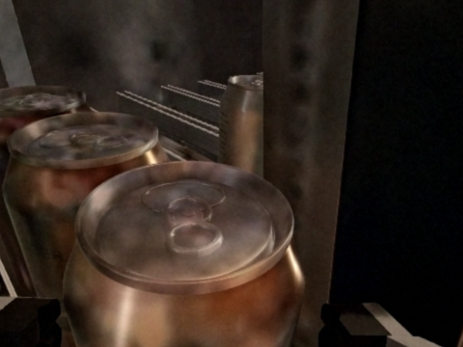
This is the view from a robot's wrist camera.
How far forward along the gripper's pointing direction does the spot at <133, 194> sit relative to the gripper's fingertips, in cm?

1.0 centimetres.

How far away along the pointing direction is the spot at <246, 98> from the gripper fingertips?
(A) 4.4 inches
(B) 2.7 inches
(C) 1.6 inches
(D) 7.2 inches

D

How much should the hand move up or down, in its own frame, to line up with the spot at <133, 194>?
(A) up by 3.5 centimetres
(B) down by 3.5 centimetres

A

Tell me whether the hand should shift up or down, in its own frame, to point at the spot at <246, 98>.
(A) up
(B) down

A

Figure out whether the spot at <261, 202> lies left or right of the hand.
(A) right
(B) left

A

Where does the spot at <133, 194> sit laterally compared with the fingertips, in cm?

Left by 1.7 centimetres.

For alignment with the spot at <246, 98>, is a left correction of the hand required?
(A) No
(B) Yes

A

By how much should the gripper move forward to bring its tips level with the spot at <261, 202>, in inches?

0.4 inches.

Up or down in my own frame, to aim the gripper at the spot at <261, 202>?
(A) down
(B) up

B

